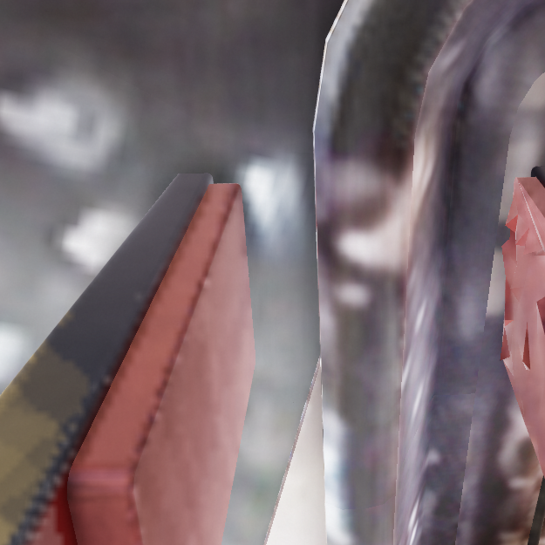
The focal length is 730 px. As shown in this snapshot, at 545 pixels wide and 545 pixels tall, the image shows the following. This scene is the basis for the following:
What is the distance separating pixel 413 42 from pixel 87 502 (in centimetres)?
3.9

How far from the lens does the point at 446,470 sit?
118mm

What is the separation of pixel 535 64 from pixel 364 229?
31mm

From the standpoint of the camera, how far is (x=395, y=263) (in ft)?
0.220

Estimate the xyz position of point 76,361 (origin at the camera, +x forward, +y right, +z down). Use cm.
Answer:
(4.4, -1.1, 0.5)

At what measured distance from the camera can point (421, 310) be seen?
0.084 m

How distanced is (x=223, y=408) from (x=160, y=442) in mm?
20

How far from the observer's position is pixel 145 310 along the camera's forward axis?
50 mm

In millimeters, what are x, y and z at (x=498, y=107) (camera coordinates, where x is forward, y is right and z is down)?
(80, 26, -19)

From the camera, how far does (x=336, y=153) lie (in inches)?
2.35

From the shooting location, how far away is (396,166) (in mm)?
61

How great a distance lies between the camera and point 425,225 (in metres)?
0.076

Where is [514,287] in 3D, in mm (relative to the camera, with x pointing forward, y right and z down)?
(69, 24, 1)

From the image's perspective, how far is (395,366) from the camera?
0.075 metres

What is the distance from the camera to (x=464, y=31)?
0.062m
